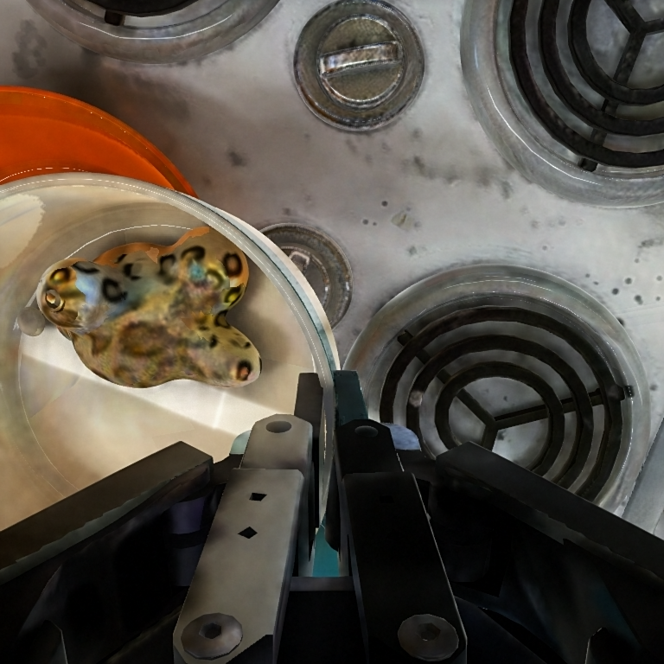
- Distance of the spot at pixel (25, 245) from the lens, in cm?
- From the viewpoint of this photo, the spot at pixel (25, 245) is 21.4 cm away.
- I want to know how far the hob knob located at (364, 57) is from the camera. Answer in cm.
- The z-distance from the camera to the hob knob located at (364, 57) is 27.0 cm.
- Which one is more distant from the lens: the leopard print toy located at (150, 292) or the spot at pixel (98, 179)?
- Between the leopard print toy located at (150, 292) and the spot at pixel (98, 179), the greater distance from the camera belongs to the leopard print toy located at (150, 292).
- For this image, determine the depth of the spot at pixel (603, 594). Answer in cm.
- Relative to the camera, the spot at pixel (603, 594) sits at a depth of 10.2 cm.
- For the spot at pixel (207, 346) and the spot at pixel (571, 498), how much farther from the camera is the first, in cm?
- Compared with the spot at pixel (571, 498), the spot at pixel (207, 346) is farther from the lens by 8.5 cm.
